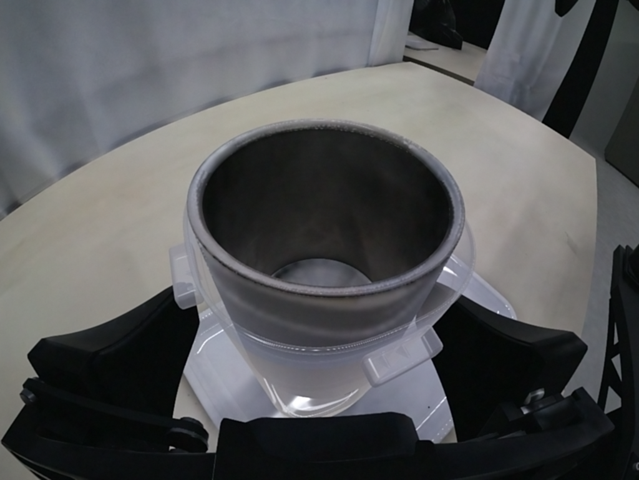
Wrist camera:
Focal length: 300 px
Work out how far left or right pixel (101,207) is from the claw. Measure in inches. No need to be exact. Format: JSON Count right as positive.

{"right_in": -11}

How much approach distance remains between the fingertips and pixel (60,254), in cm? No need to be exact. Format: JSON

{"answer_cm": 16}

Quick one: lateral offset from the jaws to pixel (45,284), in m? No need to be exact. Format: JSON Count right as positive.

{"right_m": -0.30}

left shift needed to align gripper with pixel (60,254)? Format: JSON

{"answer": true}

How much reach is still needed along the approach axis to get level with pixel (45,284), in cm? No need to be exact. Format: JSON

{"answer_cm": 12}

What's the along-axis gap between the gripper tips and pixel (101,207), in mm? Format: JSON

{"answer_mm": 227}

